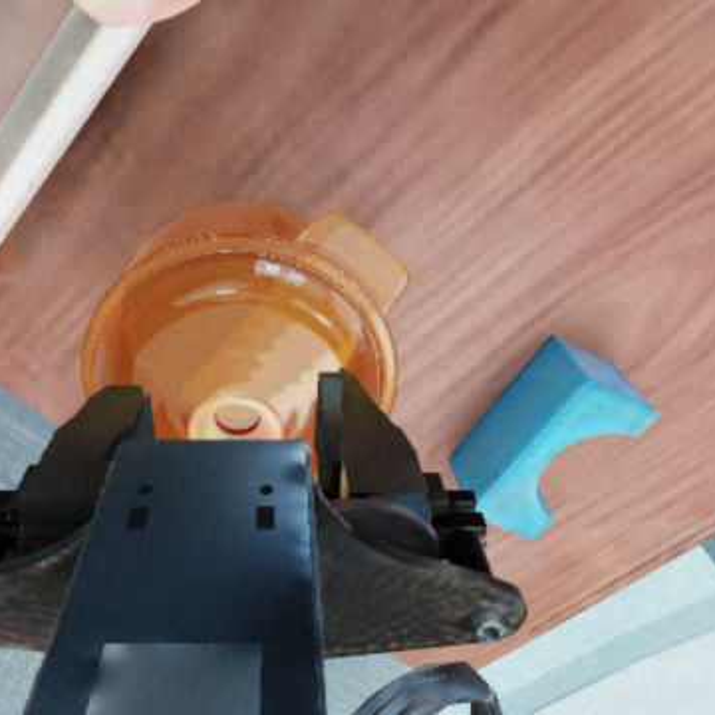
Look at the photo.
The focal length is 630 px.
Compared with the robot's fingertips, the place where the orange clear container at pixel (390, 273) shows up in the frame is higher.
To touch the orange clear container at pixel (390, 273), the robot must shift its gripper 4.0 centimeters right, 3.2 centimeters up and 1.6 centimeters forward.
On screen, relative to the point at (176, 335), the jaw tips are lower.
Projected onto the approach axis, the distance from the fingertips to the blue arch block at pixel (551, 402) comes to 3.1 centimeters.
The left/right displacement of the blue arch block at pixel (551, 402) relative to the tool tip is 9.7 centimeters right.
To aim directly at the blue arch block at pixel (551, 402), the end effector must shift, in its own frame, down.
